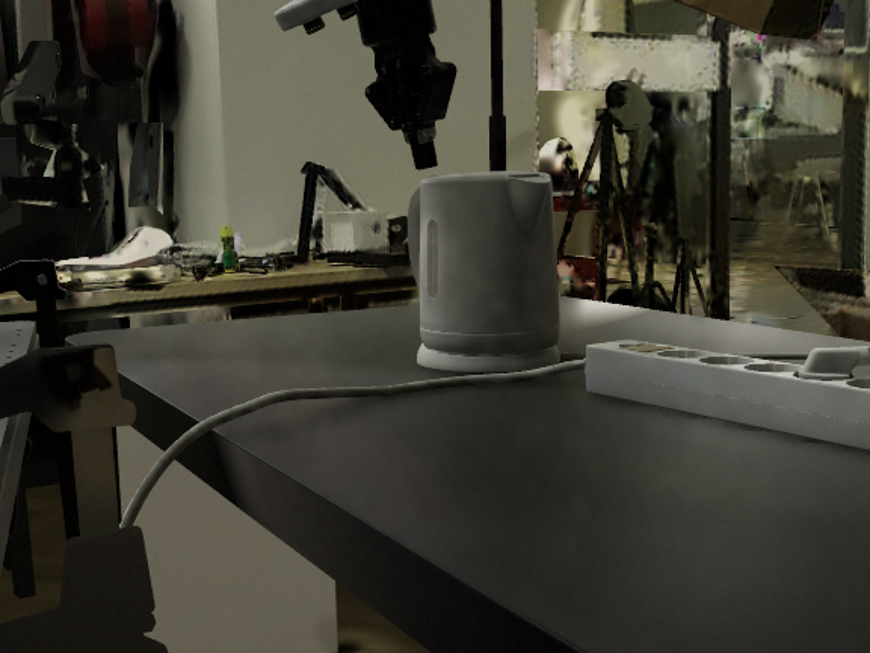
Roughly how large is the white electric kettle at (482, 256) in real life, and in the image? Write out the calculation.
Actual size ≈ 16.2 cm
Edge pixels: (477, 172), (488, 353)
Size in the image = √((488 - 477)² + (353 - 172)²) = 181 px
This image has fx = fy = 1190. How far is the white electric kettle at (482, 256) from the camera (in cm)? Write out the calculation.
Depth = focal length · actual size / size in the image = 1190 · 16.2 / 181 = 106.5 cm
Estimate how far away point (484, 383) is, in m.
1.018
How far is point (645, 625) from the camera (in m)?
0.481
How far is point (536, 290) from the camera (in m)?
1.081
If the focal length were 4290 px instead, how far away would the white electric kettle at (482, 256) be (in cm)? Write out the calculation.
Depth = focal length · actual size / size in the image = 4290 · 16.2 / 181 = 384.0 cm
